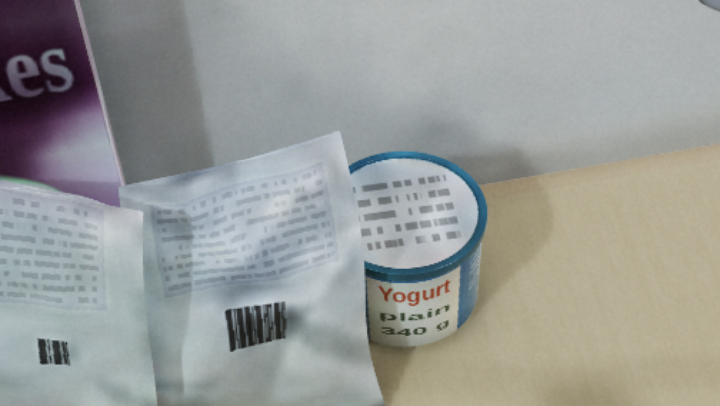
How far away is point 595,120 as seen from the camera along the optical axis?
1060 mm

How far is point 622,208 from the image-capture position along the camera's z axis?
1.039 meters

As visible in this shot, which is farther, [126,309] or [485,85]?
[485,85]

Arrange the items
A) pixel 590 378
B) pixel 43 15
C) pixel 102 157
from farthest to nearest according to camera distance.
pixel 590 378 > pixel 102 157 > pixel 43 15

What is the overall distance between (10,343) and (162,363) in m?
0.080

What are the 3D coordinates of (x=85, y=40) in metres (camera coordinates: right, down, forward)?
(-0.132, -0.078, 0.845)

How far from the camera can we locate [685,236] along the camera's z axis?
1.024 m

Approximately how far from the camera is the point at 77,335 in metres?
0.857

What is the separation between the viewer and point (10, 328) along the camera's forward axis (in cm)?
85.8

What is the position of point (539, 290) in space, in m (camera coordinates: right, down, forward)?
(0.104, 0.051, 1.004)

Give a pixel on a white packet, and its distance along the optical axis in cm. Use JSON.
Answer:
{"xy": [226, 325], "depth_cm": 89.6}

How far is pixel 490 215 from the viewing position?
1.039 m

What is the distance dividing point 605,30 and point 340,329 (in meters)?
0.241

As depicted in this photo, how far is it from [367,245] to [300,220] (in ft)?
0.250

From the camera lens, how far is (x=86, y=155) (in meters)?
0.900

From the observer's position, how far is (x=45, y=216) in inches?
32.14

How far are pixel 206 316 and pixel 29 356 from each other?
0.292ft
